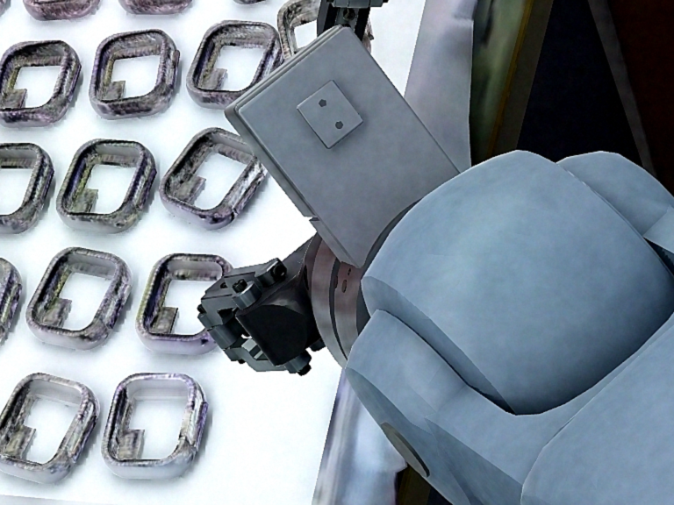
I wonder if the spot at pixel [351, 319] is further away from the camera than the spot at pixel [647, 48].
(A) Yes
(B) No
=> B
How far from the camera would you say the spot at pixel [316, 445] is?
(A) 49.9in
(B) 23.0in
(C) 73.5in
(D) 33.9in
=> D
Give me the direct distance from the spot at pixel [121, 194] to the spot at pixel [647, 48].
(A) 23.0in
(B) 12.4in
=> A
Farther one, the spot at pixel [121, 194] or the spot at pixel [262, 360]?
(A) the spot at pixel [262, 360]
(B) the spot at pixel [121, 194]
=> B
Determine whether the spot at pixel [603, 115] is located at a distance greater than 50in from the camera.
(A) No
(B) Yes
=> B
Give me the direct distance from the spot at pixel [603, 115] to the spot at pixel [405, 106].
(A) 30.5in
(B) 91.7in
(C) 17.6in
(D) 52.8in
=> D
